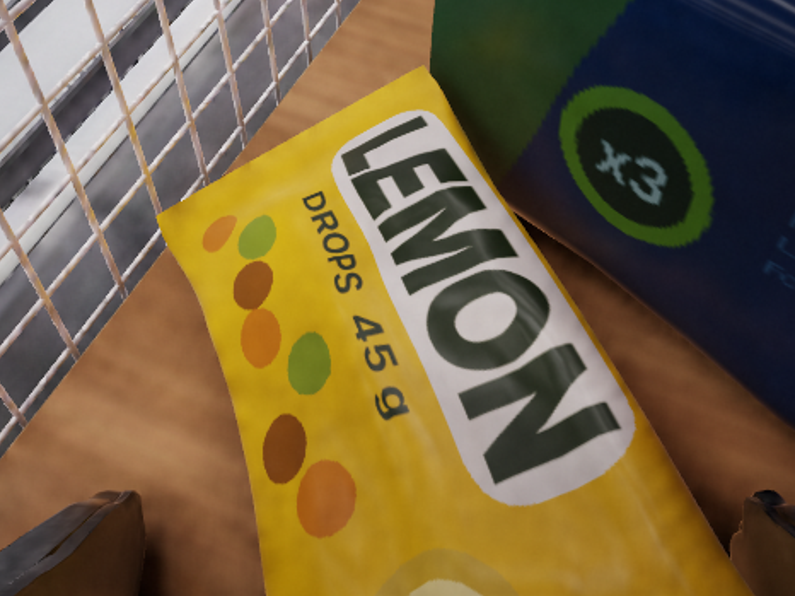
Prompt: How far is the white wire shelf rack at column 118, row 422 displaced sideways from the gripper fingers, in inches?
Response: left by 1.9 inches

Prompt: How far to the side of the end effector does the yellow packet lie, in inches?
Response: left by 0.4 inches

Prompt: Along the direction of approach, how far does the yellow packet lie ahead of the tips, in inches?
Response: 0.3 inches

